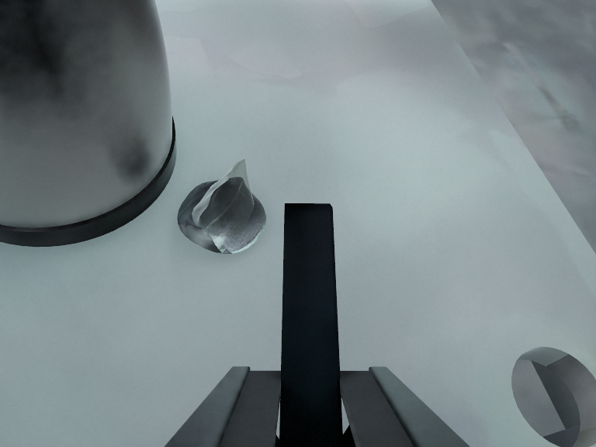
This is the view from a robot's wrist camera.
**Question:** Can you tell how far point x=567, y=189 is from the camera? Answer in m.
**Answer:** approximately 1.500m

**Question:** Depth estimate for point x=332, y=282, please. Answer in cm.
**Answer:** approximately 11.8cm

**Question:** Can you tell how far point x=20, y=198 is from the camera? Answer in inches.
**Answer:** approximately 10.3in

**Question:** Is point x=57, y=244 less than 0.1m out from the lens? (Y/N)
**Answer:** N

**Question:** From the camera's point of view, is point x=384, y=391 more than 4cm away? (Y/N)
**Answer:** Y

